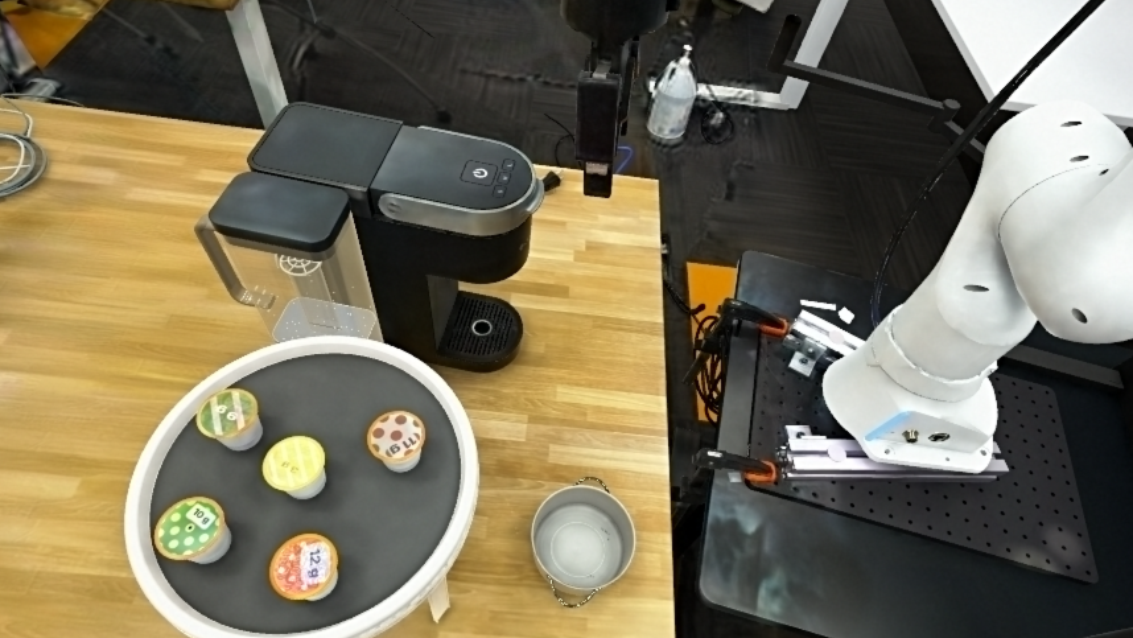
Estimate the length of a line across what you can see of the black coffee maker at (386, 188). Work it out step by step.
Physical span ≈ 29.6 cm
Opposite edges: (290, 104), (492, 282)
Span in pixels = √((492 - 290)² + (282 - 104)²) = 269 px
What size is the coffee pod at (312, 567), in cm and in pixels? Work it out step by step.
Physical span ≈ 5.1 cm
Opposite edges: (269, 567), (336, 567)
Span in pixels = 336 - 269 = 67 px
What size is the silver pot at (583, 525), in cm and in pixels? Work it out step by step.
Physical span ≈ 12.4 cm
Opposite edges: (538, 569), (627, 509)
Span in pixels = √((627 - 538)² + (569 - 509)²) = 107 px
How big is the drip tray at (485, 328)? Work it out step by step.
Physical span ≈ 11.0 cm
Opposite edges: (446, 327), (521, 342)
Span in pixels = √((521 - 446)² + (342 - 327)²) = 76 px
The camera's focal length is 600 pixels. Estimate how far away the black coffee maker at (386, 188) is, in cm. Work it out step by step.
Depth = focal length × physical span / span in pixels = 600 × 29.6 / 269 = 66.0 cm
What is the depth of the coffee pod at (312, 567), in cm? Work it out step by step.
Depth = focal length × physical span / span in pixels = 600 × 5.1 / 67 = 45.7 cm
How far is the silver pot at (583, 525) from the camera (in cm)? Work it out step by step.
Depth = focal length × physical span / span in pixels = 600 × 12.4 / 107 = 69.5 cm
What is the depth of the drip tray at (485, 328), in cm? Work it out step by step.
Depth = focal length × physical span / span in pixels = 600 × 11.0 / 76 = 86.8 cm
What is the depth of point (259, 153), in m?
0.626
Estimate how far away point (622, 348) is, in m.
0.918
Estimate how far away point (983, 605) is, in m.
0.747
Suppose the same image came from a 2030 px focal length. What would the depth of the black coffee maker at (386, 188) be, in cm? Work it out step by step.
Depth = focal length × physical span / span in pixels = 2030 × 29.6 / 269 = 223.4 cm
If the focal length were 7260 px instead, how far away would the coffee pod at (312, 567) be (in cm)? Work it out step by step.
Depth = focal length × physical span / span in pixels = 7260 × 5.1 / 67 = 552.6 cm
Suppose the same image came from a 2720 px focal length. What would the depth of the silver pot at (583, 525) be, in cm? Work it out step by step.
Depth = focal length × physical span / span in pixels = 2720 × 12.4 / 107 = 315.2 cm
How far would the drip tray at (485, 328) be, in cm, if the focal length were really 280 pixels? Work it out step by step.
Depth = focal length × physical span / span in pixels = 280 × 11.0 / 76 = 40.5 cm
